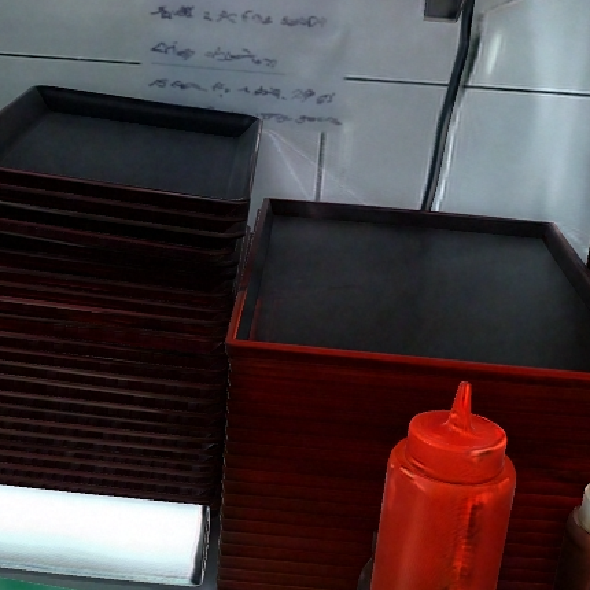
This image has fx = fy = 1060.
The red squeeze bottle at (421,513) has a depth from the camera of 25 inches.
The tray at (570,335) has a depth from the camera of 33 inches.
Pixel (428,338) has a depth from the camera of 32 inches.
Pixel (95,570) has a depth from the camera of 32 inches.
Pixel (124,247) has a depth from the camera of 32 inches.
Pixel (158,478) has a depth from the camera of 35 inches.
